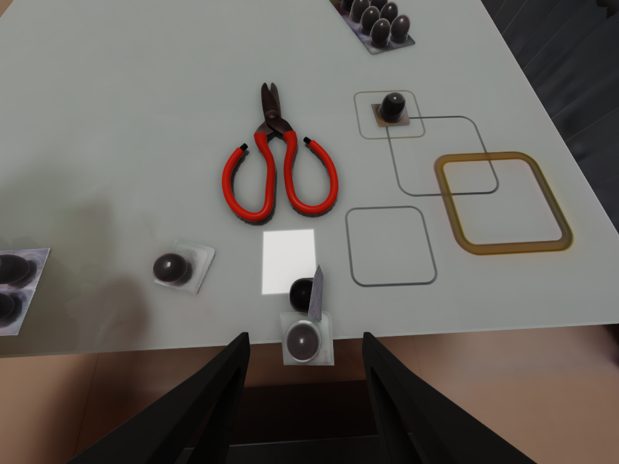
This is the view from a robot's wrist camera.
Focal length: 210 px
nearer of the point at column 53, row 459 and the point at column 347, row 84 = The point at column 347, row 84
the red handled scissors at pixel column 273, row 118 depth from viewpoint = 21.7 centimetres
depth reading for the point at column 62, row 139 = 22.0 centimetres
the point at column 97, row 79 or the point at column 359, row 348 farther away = The point at column 359, row 348
